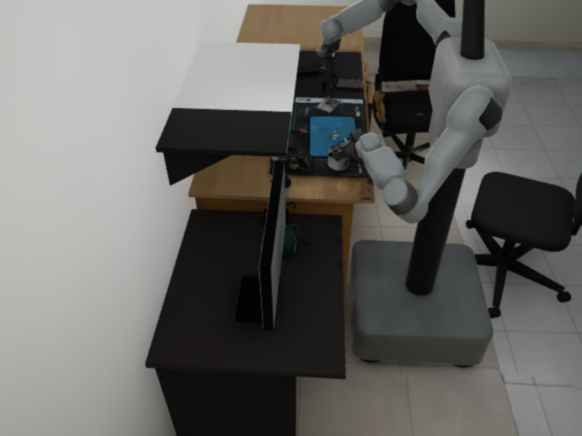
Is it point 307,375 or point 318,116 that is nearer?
point 307,375

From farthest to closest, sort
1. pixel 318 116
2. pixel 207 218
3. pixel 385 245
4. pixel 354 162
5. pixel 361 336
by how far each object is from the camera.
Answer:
pixel 385 245 → pixel 318 116 → pixel 361 336 → pixel 207 218 → pixel 354 162

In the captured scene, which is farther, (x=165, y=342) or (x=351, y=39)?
(x=351, y=39)

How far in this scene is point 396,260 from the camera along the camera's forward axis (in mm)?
2591

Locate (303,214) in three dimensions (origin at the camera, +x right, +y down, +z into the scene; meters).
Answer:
(0.048, -0.013, 2.139)

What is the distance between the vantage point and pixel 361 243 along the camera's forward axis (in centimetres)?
267.1

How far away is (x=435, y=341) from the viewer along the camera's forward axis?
2289 millimetres

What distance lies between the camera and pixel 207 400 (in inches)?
71.05

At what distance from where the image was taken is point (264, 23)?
127.56 inches

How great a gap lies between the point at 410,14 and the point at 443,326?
6.071 ft

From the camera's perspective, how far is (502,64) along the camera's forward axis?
1678 mm

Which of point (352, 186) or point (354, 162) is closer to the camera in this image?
point (354, 162)

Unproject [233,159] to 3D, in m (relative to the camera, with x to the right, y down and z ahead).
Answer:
(-0.240, -0.243, 2.259)

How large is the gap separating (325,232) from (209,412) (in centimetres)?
76.5

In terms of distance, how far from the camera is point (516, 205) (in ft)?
8.436

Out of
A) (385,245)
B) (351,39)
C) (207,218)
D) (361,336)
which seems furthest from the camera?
(351,39)

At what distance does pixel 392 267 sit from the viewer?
2557 millimetres

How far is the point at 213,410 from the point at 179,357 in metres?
0.298

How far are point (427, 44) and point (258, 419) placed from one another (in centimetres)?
241.3

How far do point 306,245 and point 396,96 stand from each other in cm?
166.3

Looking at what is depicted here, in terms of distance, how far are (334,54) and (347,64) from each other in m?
0.569

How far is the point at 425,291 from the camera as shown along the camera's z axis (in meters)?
2.413

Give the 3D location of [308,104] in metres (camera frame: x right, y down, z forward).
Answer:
(0.083, -0.533, 2.563)
